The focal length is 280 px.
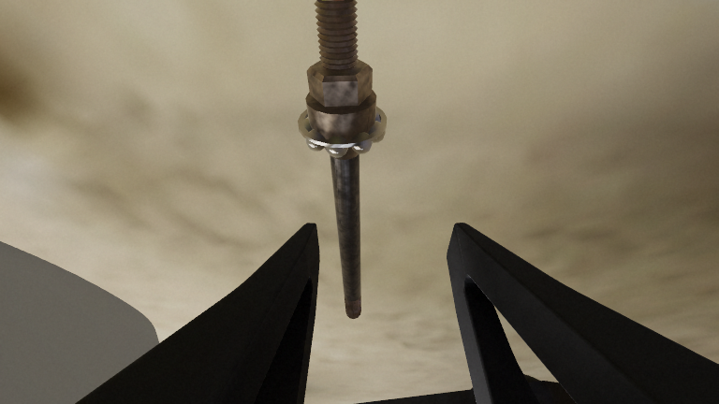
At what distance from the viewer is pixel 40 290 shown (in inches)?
5.14

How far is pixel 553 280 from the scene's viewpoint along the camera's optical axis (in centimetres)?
4.9

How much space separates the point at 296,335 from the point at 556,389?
16.4cm

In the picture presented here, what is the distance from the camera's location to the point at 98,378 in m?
0.14

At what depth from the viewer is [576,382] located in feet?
0.12

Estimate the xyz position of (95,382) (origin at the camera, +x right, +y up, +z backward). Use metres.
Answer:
(-0.125, -0.085, -0.134)

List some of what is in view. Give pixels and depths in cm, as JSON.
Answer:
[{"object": "threaded metal rod", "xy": [349, 130], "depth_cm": 7.2}]

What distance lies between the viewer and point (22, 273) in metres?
0.13

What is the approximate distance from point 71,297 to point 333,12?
0.18 metres

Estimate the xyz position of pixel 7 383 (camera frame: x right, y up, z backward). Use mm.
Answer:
(-134, -69, -107)

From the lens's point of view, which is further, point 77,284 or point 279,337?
point 77,284

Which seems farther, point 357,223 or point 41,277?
point 41,277

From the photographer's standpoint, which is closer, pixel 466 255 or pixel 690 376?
pixel 690 376

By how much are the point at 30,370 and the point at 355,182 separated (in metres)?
0.15

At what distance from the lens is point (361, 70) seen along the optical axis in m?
0.07

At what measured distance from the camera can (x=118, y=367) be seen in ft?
0.48

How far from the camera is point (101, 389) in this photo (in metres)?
0.03
